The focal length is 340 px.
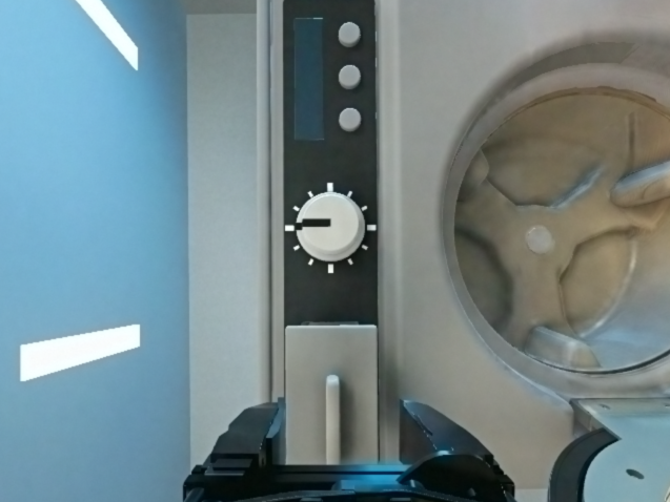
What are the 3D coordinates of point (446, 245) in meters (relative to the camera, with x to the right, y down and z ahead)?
(0.086, -0.001, 0.271)

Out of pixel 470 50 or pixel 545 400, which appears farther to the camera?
pixel 470 50

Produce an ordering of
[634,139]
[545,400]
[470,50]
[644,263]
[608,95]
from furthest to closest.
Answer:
[644,263] > [634,139] > [608,95] > [470,50] > [545,400]

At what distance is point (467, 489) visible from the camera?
0.092 meters

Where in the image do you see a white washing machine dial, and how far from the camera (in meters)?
(329,237), 0.236 meters

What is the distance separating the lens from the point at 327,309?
248mm

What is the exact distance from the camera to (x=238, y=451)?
95 millimetres

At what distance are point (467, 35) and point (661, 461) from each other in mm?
290

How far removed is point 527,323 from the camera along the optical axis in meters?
0.345

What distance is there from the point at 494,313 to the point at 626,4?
0.260 meters

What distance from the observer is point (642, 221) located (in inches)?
14.20

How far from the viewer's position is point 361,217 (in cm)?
25.1

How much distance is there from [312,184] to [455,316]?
14.0 centimetres

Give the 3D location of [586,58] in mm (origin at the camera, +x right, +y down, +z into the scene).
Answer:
(191, -143, 285)

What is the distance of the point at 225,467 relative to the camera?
89 millimetres

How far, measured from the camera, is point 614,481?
0.165 m

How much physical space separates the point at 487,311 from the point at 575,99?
0.203 metres

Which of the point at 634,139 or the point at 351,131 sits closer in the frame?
the point at 351,131
